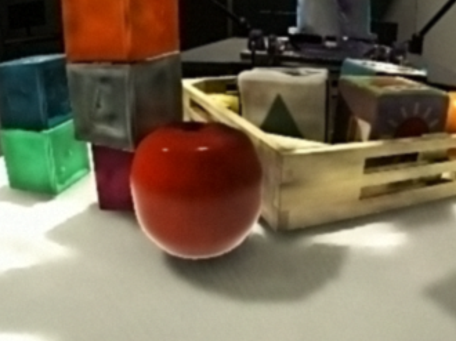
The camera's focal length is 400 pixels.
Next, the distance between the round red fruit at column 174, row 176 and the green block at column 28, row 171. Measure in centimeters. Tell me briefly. It comes to 17.5cm.
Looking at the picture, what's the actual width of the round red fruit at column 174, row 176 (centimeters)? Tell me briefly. 6.8cm
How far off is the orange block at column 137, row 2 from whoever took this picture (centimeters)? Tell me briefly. Around 21.7cm.
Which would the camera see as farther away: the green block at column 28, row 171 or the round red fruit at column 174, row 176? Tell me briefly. The more distant is the green block.
